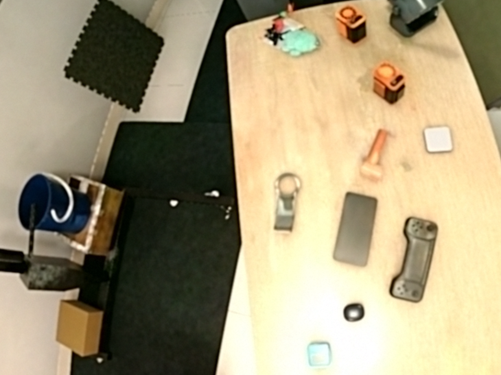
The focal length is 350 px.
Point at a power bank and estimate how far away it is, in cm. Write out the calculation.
Pixel: (359, 249)
Opposite edges: (349, 263), (363, 194)
Size in the image = sqrt((363 - 349)^2 + (263 - 194)^2) = 70 px
True size ≈ 17.2 cm
Distance = focal length * true size / size in the image = 350 * 17.2 / 70 = 86.0 cm
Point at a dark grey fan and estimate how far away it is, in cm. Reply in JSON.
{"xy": [411, 3], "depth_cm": 71.4}
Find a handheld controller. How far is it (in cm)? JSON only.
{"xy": [408, 280], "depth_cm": 74.2}
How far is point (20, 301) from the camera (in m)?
1.52
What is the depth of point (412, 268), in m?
0.74
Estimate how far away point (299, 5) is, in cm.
164.1
